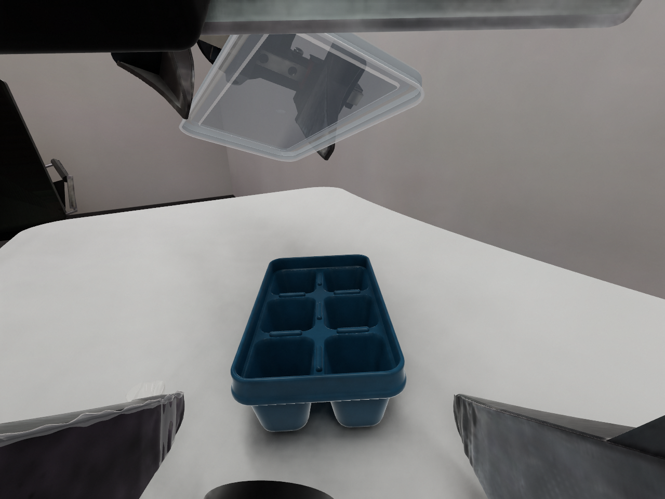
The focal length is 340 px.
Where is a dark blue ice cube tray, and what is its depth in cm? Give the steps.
Pixel: (314, 338)
Endpoints: (238, 347), (397, 338)
Size in pixels = √((397 − 238)² + (347 − 338)²) = 159 px
Real size ≈ 6.3 cm
Distance from the camera = focal length × real size / size in pixels = 340 × 6.3 / 159 = 13.5 cm
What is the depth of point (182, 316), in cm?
21.8
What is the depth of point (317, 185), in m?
1.450
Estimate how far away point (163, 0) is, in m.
0.022
